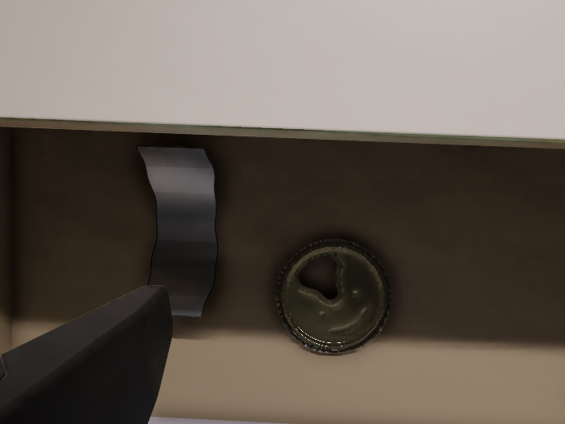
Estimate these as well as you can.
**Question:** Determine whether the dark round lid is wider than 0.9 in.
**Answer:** yes

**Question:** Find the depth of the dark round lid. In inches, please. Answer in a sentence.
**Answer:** Relative to the camera, the dark round lid sits at a depth of 10.8 in.

